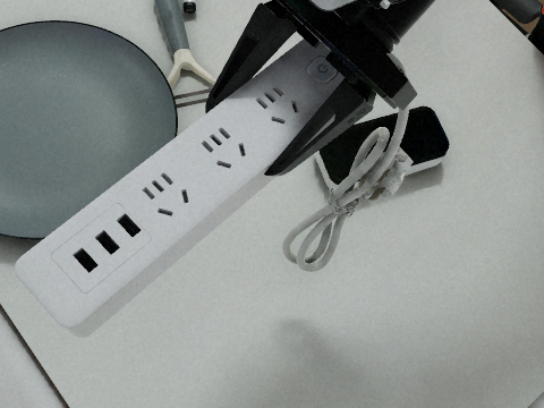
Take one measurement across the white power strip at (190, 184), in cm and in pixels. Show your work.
True size ≈ 5.4 cm
Opposite edges: (161, 148), (221, 223)
Size in the image = √((221 - 161)² + (223 - 148)²) = 96 px
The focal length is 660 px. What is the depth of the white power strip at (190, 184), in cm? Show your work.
Depth = focal length × true size / size in the image = 660 × 5.4 / 96 = 37.1 cm
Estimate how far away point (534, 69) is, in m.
0.728
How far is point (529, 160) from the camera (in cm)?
68.2
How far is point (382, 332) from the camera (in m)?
0.588
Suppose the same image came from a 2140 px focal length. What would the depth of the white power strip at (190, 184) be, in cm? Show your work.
Depth = focal length × true size / size in the image = 2140 × 5.4 / 96 = 120.4 cm
